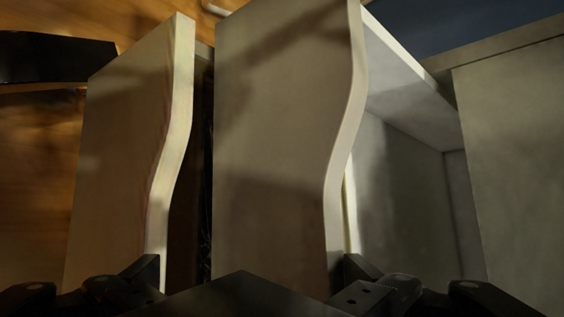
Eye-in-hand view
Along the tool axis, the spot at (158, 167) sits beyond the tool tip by 1.2 inches.
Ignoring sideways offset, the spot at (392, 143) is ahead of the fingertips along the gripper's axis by 9.9 inches.
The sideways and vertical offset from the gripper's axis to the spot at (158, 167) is 2.3 inches left and 2.0 inches up.
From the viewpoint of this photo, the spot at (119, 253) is 8.4 inches away.
